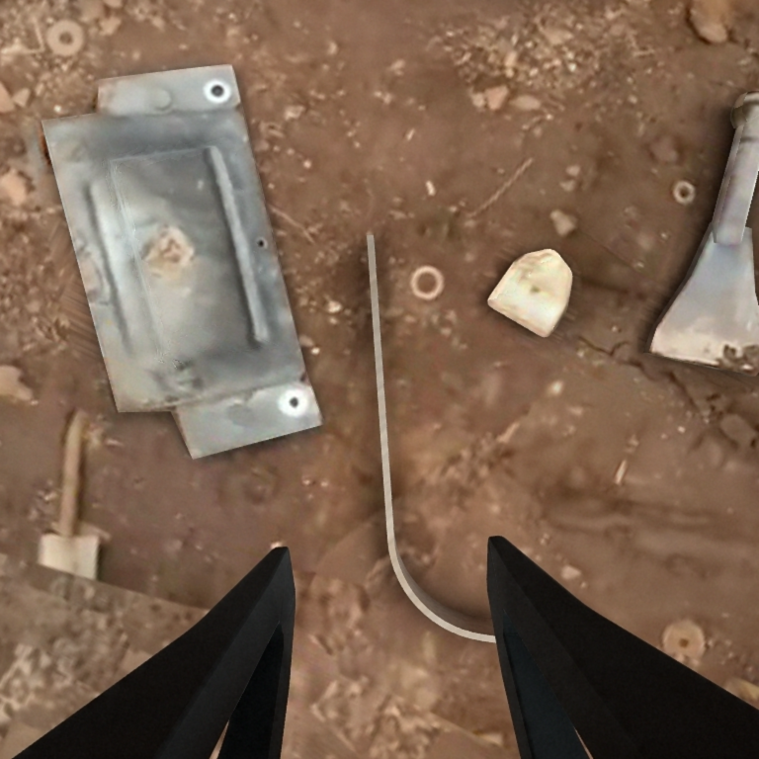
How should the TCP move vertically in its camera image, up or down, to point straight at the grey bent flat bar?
down
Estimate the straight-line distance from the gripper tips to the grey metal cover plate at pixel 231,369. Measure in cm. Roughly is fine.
18 centimetres
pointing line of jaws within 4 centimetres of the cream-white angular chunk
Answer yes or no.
no
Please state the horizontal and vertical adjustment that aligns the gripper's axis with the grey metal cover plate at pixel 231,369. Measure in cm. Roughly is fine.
left by 7 centimetres and down by 2 centimetres
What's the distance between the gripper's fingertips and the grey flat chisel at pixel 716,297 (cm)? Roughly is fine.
23 centimetres
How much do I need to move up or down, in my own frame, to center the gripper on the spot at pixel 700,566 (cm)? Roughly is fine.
down by 11 centimetres
